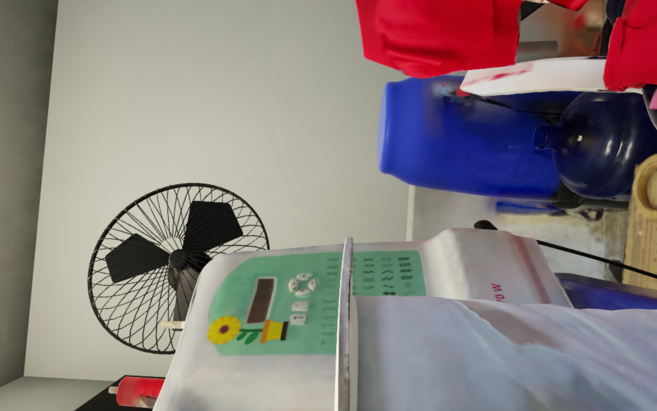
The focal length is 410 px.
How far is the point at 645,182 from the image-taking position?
2.337ft

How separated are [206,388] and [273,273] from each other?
0.340 ft

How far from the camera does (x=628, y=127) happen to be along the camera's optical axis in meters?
0.809

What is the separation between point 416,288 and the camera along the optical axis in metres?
0.322

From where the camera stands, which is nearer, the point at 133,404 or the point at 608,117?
the point at 133,404

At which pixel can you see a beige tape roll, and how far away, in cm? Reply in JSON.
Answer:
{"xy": [640, 178], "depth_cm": 70.9}

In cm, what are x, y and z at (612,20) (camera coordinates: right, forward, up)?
(45.4, 65.4, 29.5)

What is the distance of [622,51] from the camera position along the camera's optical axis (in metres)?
0.532

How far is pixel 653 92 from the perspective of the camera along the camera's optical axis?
1.788ft

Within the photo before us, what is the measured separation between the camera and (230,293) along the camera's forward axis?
33.9 cm

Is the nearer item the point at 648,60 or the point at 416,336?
the point at 416,336

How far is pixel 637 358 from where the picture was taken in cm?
9.6

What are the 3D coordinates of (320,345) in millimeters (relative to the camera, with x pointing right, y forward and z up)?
(-6, 289, -99)

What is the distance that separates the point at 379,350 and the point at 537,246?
11.98 inches

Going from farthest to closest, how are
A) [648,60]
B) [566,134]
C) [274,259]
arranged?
[566,134] → [648,60] → [274,259]

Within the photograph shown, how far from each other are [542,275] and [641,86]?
38.9cm

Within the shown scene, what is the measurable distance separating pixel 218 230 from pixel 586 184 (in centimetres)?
86.0

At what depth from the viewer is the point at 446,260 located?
33.6 centimetres
